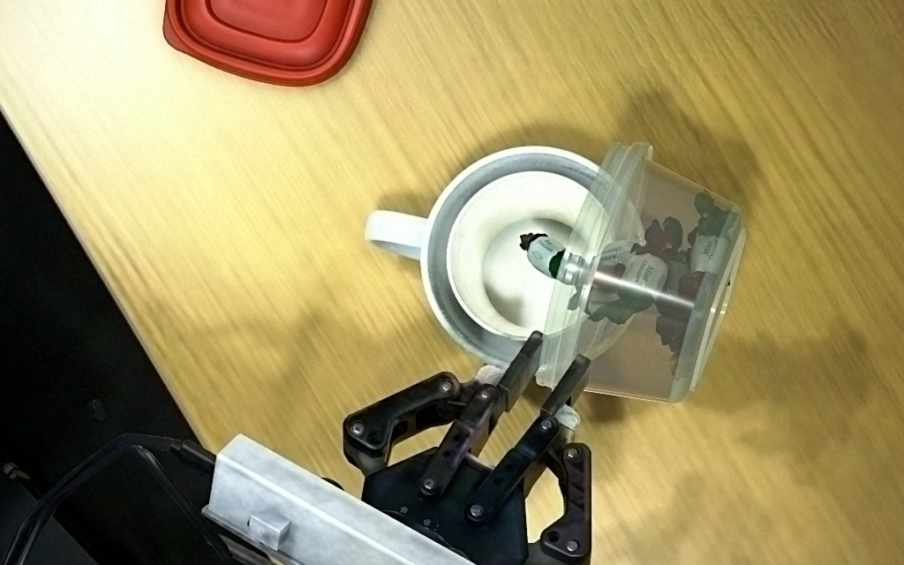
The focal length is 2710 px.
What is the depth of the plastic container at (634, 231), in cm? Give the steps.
Physical span ~ 11.1 cm
Edge pixels: (607, 394), (680, 175)
Span in pixels = sqrt((680 - 607)**2 + (394 - 175)**2) = 231 px
Depth = focal length * physical span / span in pixels = 2710 * 11.1 / 231 = 130.2 cm
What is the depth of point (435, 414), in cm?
128.7
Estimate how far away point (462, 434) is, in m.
1.251
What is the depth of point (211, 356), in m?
1.519
